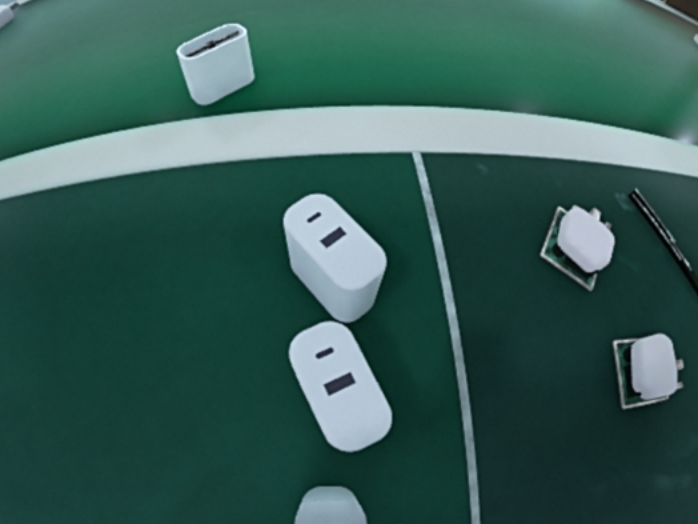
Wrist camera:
### How wide is the white charger casing at (337, 254), for grasping purposes?
About 55 mm

### Estimate, in the real 3D scene, the distance from the white charger casing at (337, 254) to the circuit board at (637, 374).
About 168 mm

